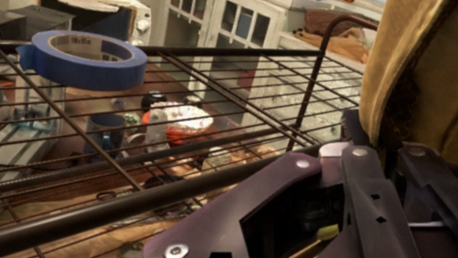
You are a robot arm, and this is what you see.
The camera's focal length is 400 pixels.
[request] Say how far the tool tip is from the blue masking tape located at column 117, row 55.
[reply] It's 36.5 centimetres.
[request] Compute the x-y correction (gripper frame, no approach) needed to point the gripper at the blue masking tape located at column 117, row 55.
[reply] Move 21.3 centimetres left and 4.2 centimetres down.
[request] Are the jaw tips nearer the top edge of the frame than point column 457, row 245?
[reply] Yes.
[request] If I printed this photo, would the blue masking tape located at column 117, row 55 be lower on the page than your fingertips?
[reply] No.
